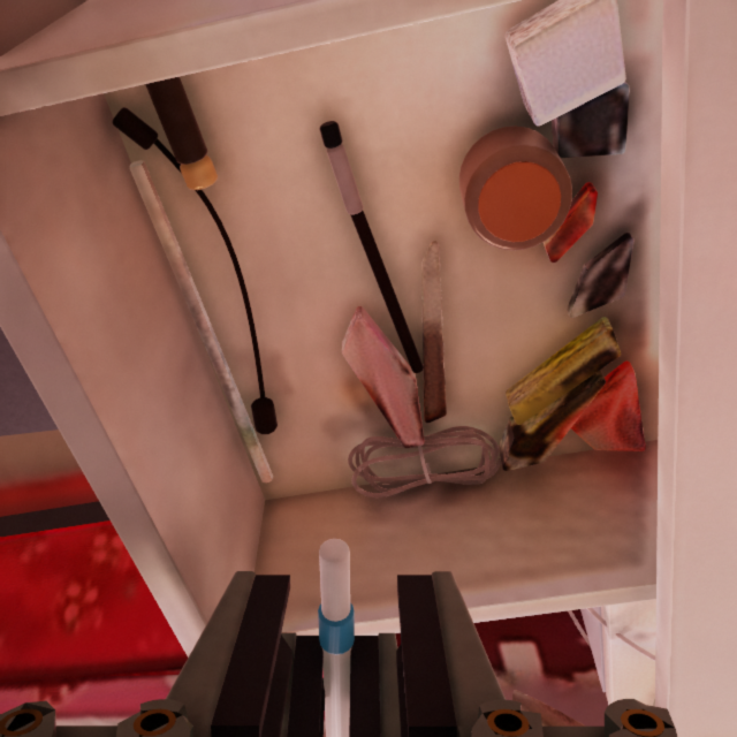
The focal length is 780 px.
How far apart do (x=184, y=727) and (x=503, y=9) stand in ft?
0.892

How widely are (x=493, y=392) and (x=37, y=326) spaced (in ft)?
0.755

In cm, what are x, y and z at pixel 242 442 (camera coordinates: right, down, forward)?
(-6.8, 4.0, 41.7)

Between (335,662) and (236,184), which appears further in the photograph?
(236,184)

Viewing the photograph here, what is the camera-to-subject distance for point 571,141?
0.308m

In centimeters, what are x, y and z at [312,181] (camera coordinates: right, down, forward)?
(-2.4, -8.0, 33.2)

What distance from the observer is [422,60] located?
0.304 meters

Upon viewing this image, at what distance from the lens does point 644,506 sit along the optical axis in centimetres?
38.1

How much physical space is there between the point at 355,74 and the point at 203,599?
22.2 centimetres

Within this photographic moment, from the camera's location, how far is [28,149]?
244 mm

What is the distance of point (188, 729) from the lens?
111mm

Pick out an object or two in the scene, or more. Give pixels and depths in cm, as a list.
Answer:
- coiled cable (489, 469): 41.2 cm
- long thin rod (138, 175): 32.3 cm
- white box (582, 32): 27.4 cm
- slim brown stick (439, 410): 40.0 cm

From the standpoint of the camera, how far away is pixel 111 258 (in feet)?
0.956

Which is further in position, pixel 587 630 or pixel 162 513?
pixel 587 630

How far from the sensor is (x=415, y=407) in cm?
38.9

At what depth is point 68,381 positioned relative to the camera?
0.252 metres

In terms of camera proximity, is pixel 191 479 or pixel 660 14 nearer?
pixel 660 14
